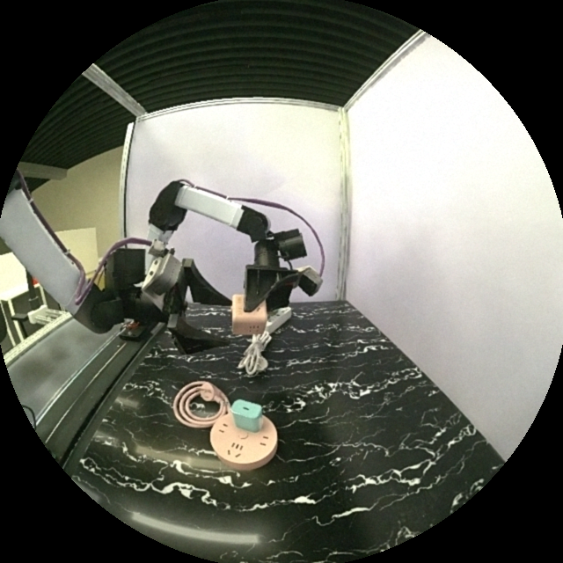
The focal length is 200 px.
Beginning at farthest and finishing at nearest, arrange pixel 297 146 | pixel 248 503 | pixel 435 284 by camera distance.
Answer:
pixel 297 146 > pixel 435 284 > pixel 248 503

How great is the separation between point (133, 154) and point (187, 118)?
0.319 meters

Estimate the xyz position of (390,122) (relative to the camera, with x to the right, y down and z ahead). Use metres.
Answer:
(0.350, -0.511, 0.426)

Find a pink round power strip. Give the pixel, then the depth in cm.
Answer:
[243, 447], 20.7 cm

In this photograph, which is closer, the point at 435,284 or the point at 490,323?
the point at 490,323

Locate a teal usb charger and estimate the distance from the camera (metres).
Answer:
(245, 412), 0.232 metres

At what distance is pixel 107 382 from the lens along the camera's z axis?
289 millimetres

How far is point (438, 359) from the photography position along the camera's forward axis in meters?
0.343

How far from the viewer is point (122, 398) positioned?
26.8 centimetres

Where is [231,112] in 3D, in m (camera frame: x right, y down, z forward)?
(-0.224, -0.762, 0.645)

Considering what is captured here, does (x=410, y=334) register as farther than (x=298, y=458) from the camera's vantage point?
Yes

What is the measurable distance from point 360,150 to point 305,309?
0.692 metres

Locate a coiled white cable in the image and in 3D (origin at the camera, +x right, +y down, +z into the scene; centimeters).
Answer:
(255, 347), at (-6.0, 15.2, 44.2)

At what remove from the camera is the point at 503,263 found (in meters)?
0.188

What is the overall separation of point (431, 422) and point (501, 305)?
0.817ft

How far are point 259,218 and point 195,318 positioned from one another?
446mm

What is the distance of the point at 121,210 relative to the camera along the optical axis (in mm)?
704

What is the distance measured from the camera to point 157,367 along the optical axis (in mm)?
387

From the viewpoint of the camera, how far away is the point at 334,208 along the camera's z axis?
0.820m

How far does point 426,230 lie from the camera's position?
393mm
